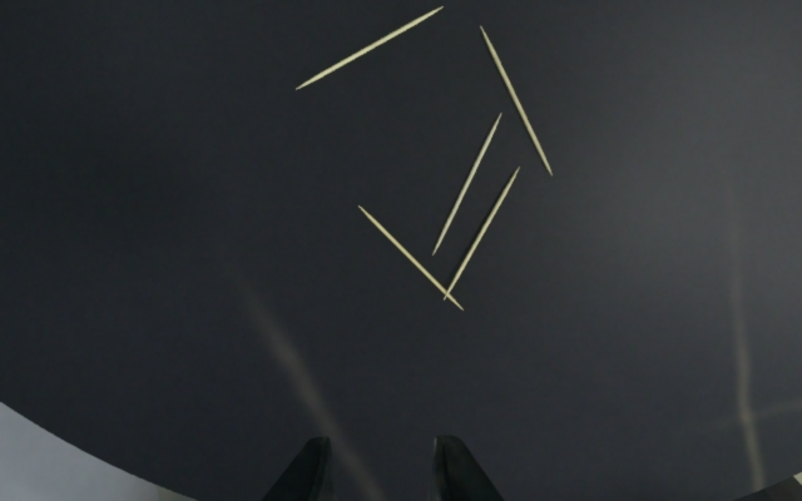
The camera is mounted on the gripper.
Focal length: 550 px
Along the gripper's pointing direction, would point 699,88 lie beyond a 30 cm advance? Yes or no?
no
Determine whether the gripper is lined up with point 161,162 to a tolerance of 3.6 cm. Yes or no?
no
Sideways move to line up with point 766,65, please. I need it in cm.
That's 13.9 cm right.
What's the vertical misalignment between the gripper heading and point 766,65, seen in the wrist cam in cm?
5.1 cm up relative to the gripper axis.
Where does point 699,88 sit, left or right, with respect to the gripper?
Right!
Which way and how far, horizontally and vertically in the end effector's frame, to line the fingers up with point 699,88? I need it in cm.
Move the gripper 11.7 cm right and 4.3 cm up.
